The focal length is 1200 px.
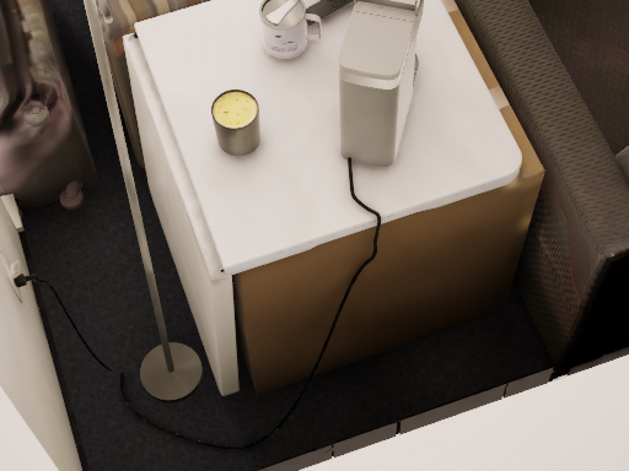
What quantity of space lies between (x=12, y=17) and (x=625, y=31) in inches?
54.18

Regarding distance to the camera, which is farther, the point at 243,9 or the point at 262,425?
the point at 262,425

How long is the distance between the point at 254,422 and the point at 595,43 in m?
1.147

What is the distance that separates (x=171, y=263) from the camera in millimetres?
2948

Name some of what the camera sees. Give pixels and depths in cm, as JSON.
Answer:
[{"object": "candle jar", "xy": [232, 131], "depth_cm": 220.4}, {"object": "gray coffee maker", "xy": [366, 126], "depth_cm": 215.7}, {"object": "white mug", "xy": [284, 47], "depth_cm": 235.4}]

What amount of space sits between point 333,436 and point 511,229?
641mm

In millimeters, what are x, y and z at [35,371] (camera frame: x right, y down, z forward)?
(-540, 262, 2327)

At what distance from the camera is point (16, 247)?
2737mm

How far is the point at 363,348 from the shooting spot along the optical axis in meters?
2.756

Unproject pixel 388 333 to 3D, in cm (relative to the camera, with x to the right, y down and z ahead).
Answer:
(16.8, 22.1, 272.7)

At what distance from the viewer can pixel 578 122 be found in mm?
2368

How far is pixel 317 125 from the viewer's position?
2316 mm

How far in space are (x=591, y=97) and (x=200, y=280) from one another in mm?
944

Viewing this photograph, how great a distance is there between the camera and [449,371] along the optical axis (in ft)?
9.178

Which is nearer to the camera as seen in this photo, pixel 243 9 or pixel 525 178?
pixel 525 178

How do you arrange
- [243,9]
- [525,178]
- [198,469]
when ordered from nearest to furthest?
[525,178], [243,9], [198,469]

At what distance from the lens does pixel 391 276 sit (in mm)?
2471

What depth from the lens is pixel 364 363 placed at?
2.811 meters
